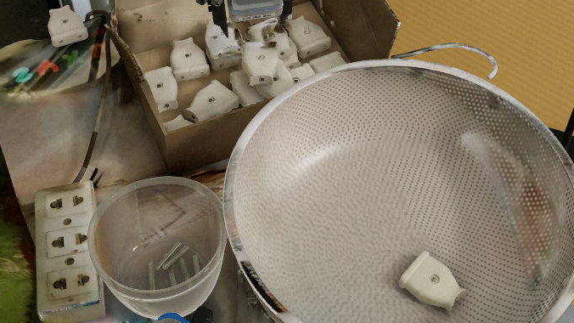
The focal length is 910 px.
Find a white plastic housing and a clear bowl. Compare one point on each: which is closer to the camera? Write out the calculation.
White plastic housing: at (60, 31), depth ≈ 92.8 cm
Clear bowl: at (149, 221), depth ≈ 76.0 cm
Depths: 76.0 < 92.8
Answer: clear bowl
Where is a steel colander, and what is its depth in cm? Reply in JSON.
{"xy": [345, 242], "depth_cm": 77.0}
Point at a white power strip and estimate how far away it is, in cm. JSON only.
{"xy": [59, 297], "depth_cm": 70.3}
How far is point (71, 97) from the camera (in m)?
0.885
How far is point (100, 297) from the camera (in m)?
0.705
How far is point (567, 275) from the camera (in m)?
0.701
